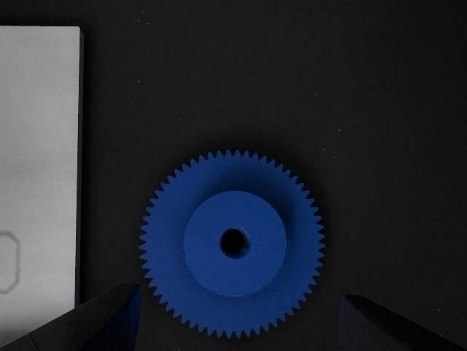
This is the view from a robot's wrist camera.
The Euclidean distance from the gripper fingertips to the blue large disc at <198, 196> is 56 mm.
The sideways and vertical offset from the gripper's axis to the point at <363, 8> is 52 mm right and 78 mm up.
The point at <39, 136> lies roughly 97 mm from the fingertips.
Getting the TCP in line with the point at <82, 56> takes 54 mm left and 59 mm up.
The axial distance from the jaws to the point at <363, 8> is 90 mm.
